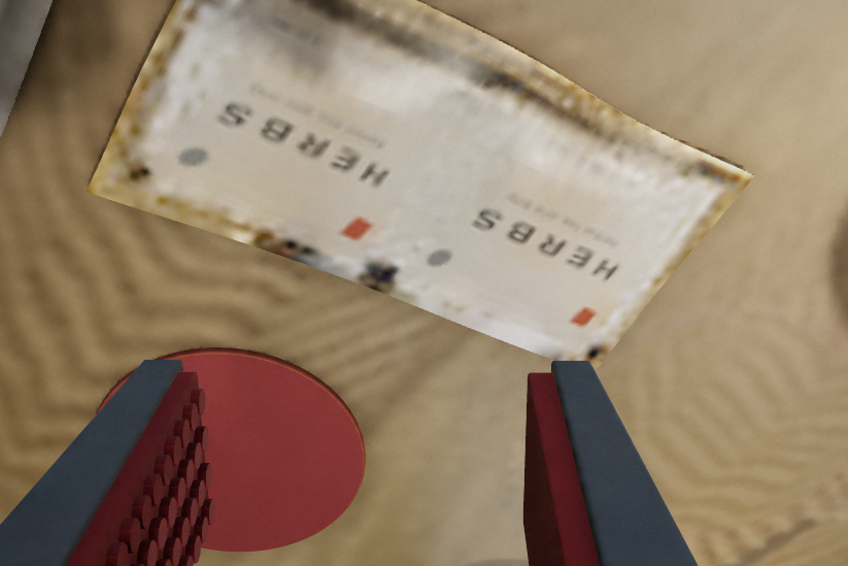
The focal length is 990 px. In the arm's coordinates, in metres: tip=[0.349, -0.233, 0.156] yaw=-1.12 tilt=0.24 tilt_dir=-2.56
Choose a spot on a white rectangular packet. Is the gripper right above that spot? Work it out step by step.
White rectangular packet: at (432, 194)
Going straight down, the gripper lands at: (388, 37)
Error right in the image ~ 0.011 m
Error up in the image ~ -0.044 m
Image right, in the arm's axes = (cos(yaw), sin(yaw)) = (cos(-1.12), sin(-1.12)) = (0.436, -0.900)
Image up, in the arm's axes = (-sin(yaw), cos(yaw)) = (0.900, 0.436)
Move = error right * image right + error up * image up = 0.011 * (0.436, -0.900) + (-0.044) * (0.900, 0.436) = (-0.035, -0.029) m
Target = tip + move = (0.349, -0.233) + (-0.035, -0.029) = (0.314, -0.262) m
Distance to move = sqrt((-0.035)**2 + (-0.029)**2) = 0.045 m
Lined up (within 0.02 m)? 0.045 >= 0.02, so no
